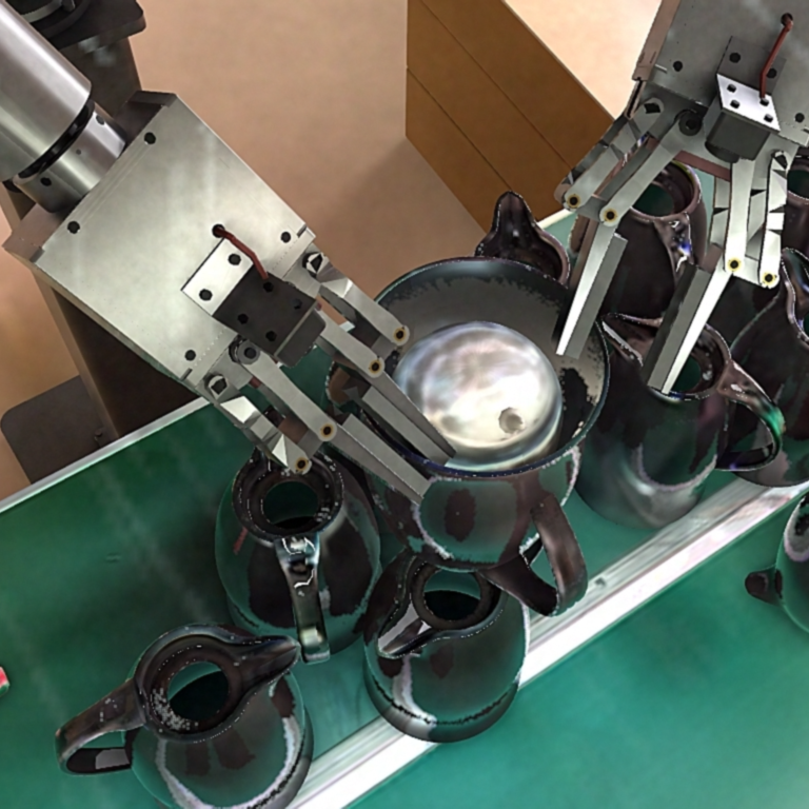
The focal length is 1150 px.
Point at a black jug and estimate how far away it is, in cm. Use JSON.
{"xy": [166, 757], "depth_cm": 73.0}
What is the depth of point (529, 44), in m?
1.644
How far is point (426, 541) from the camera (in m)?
0.629
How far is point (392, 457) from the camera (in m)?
0.537
